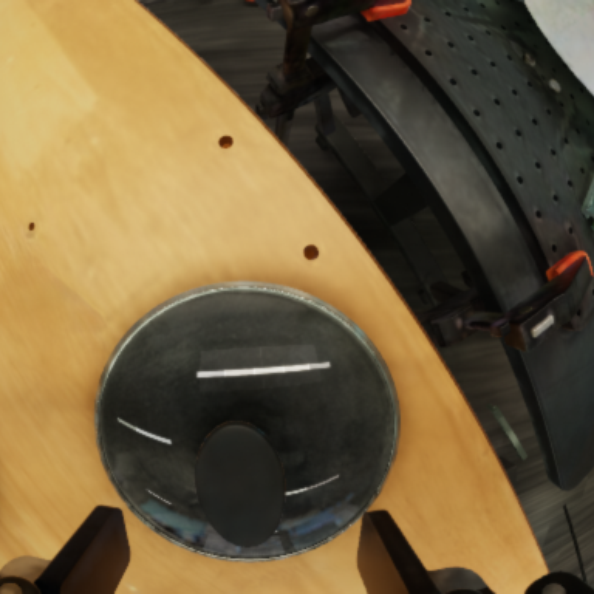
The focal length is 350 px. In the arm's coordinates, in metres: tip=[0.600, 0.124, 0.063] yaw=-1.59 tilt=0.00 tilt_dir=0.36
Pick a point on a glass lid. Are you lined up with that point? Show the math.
Glass lid: at (218, 379)
Where the gripper would land: (246, 474)
Error right in the picture ≈ -0.014 m
Error up in the picture ≈ 0.031 m
Picture right, in the arm's axes = (cos(yaw), sin(yaw)) = (cos(-1.59), sin(-1.59)) = (-0.019, -1.000)
Picture up, in the arm's axes = (-sin(yaw), cos(yaw)) = (1.000, -0.019)
Move = error right · picture right + error up · picture up = -0.014 · (-0.019, -1.000) + 0.031 · (1.000, -0.019) = (0.031, 0.013) m
Target = tip + move = (0.600, 0.124) + (0.031, 0.013) = (0.631, 0.137) m
Distance to move = √(0.031² + 0.013²) = 0.034 m
Lined up (within 0.02 m)? 0.034 ≥ 0.02, so no
